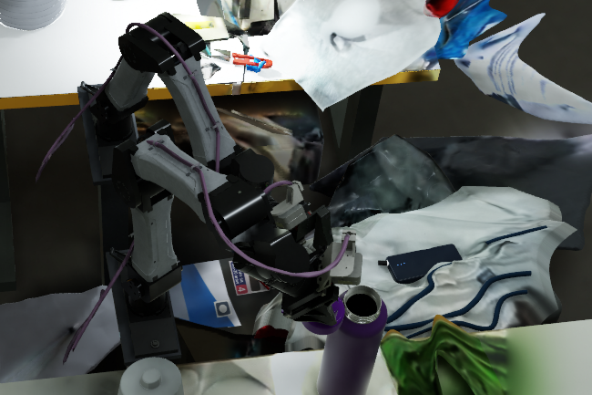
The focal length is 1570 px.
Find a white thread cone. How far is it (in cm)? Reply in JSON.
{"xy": [158, 390], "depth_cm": 253.6}
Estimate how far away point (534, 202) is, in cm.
321.2
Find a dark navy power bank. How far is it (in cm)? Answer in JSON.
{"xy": [423, 262], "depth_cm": 298.1}
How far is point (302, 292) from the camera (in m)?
2.27
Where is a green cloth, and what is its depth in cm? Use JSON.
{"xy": [410, 362], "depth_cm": 275.2}
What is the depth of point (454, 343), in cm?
276.8
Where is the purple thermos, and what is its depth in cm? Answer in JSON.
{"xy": [370, 319], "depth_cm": 247.2}
